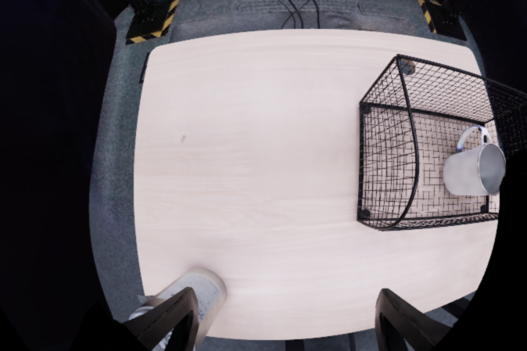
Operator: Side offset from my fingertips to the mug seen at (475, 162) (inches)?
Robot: About 11 inches to the right.
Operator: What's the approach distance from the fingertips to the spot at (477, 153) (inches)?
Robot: About 8 inches along the axis.
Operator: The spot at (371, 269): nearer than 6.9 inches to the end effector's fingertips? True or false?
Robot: false
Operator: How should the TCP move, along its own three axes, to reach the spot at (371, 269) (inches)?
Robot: The hand-frame displacement from the fingertips to the spot at (371, 269) is 6 inches to the right, 7 inches down and 8 inches forward.
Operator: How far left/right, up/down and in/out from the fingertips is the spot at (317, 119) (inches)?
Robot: 2 inches to the right, 2 inches up and 12 inches forward in the hand's frame.
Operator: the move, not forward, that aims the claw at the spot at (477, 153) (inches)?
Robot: Correction is 12 inches to the right and 1 inch up.
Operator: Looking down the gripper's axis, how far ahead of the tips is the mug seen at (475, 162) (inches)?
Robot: Around 7 inches to go.
